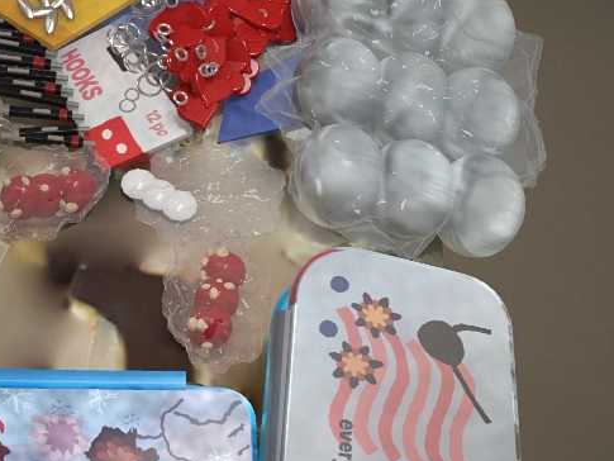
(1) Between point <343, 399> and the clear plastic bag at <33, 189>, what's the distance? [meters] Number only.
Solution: 0.26
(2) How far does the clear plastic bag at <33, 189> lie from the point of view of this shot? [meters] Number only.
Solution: 1.37
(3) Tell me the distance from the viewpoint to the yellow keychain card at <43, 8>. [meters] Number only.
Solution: 1.44
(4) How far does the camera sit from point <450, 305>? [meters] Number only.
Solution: 1.29
